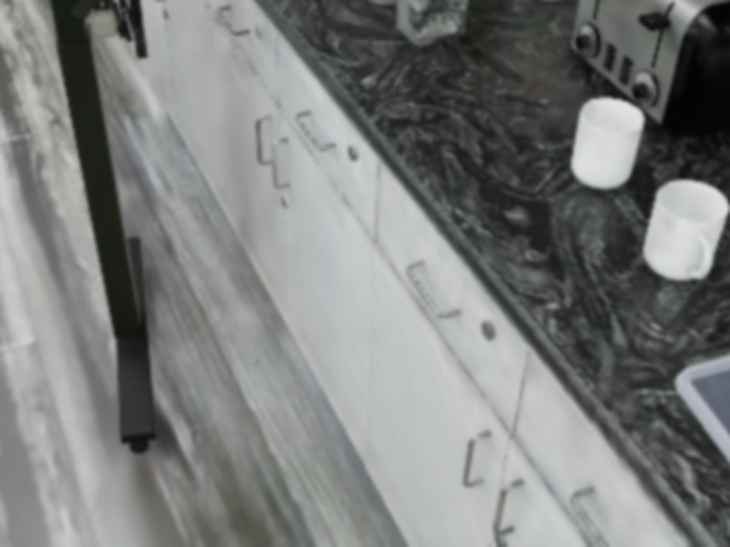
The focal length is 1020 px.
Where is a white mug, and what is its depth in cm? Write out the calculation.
Location: (693, 242)
Opposite edges: (673, 278), (697, 182)
Span in the image = √((697 - 673)² + (278 - 182)²) = 99 px
Real span ≈ 11.3 cm
Depth = focal length × real span / span in the image = 1020 × 11.3 / 99 = 116.4 cm
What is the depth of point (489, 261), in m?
1.194
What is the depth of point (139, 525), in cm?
194.5
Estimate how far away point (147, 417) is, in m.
2.038
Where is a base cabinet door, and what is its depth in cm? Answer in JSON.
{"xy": [436, 440], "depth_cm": 151.4}
